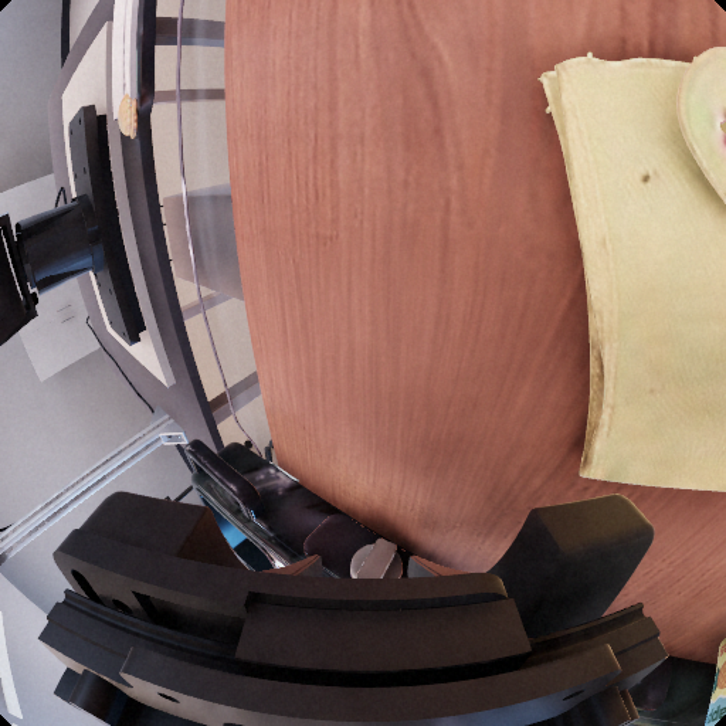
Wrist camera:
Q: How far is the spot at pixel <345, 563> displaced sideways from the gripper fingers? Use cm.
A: 1.0 left
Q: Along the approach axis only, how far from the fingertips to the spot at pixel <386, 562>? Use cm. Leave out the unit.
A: 0.9
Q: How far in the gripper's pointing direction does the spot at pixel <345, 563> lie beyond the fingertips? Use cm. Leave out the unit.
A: 1.7
